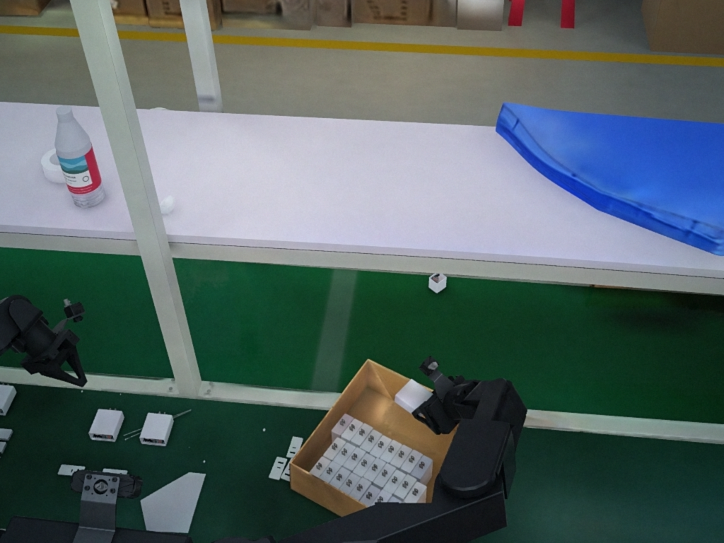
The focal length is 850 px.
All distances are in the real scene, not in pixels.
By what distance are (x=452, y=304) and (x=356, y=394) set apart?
371mm

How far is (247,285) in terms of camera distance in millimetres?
2117

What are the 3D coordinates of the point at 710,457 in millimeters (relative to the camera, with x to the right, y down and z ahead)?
(715, 383, 1744)

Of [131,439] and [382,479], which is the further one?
[131,439]

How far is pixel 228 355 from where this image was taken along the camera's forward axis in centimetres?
195.9

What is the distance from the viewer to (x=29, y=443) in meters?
1.794

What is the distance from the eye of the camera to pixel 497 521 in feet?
4.046

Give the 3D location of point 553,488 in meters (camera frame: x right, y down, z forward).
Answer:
(0.384, 0.434, 1.700)

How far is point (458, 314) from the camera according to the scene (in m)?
2.036

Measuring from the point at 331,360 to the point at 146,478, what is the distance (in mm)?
477

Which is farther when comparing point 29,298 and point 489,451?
point 29,298

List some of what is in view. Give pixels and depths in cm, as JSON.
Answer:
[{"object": "flat white sheet", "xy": [160, 512], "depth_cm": 167.2}, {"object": "bottle", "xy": [77, 162], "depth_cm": 156.0}, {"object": "white charger shell", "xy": [100, 428], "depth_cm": 178.8}]

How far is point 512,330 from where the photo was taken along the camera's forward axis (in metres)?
1.999

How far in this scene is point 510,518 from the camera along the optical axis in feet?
5.429

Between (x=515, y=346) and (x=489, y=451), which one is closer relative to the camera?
(x=489, y=451)

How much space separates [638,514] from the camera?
165.7 centimetres

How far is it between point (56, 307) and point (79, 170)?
24.11 inches

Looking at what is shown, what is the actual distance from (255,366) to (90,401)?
0.367 metres
